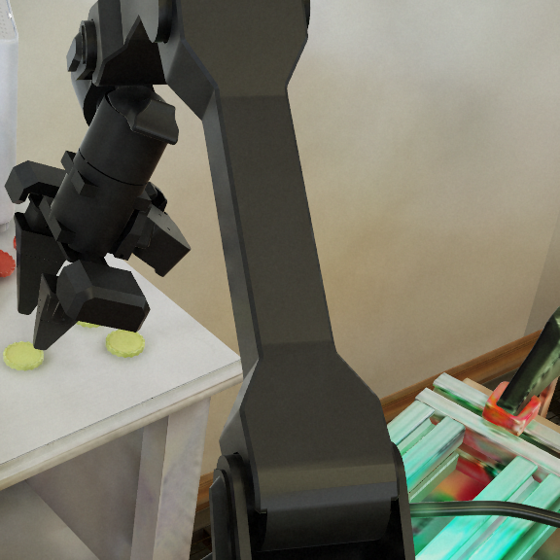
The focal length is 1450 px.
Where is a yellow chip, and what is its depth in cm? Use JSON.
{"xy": [32, 357], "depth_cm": 114.3}
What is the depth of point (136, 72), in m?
1.00
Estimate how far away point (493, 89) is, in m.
1.86
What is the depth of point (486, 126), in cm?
189.9
